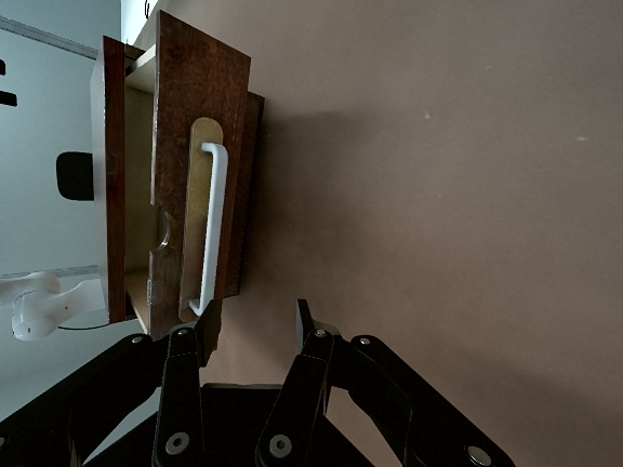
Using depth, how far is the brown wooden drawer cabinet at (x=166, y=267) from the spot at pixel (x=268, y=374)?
0.281 m
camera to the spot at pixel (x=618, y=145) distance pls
0.169 m
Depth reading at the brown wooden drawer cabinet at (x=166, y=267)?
0.207 m
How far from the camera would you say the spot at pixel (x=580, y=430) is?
0.183 m
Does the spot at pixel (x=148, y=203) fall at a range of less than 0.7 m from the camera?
Yes
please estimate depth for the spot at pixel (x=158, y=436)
0.055 m
